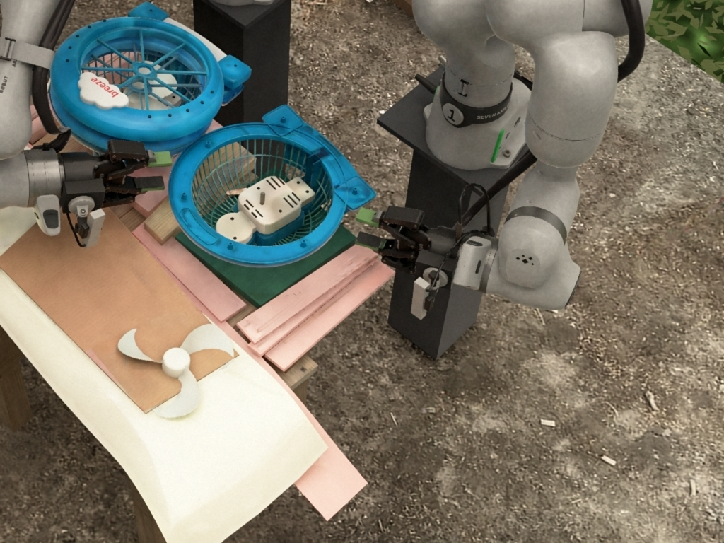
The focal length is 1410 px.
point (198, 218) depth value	2.22 m
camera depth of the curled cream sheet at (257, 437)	2.13 m
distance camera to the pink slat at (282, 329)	2.26 m
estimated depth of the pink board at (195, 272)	2.30 m
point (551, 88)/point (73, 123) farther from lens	Point (73, 123)
